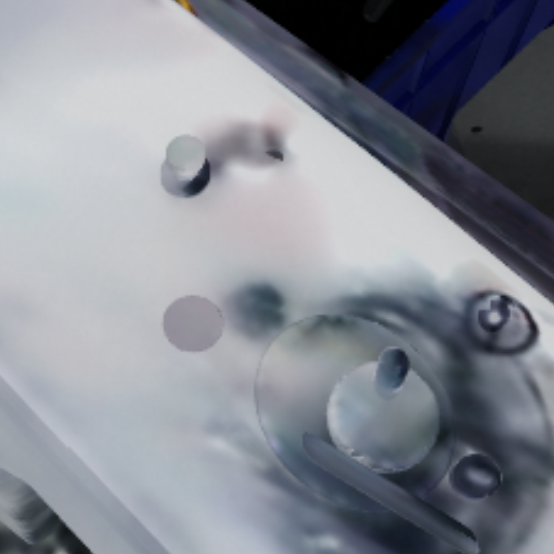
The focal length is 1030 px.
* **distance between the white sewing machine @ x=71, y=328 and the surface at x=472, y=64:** 111.4 centimetres.
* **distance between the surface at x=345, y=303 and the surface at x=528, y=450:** 4.6 centimetres.
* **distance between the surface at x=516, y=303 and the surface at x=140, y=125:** 9.3 centimetres.
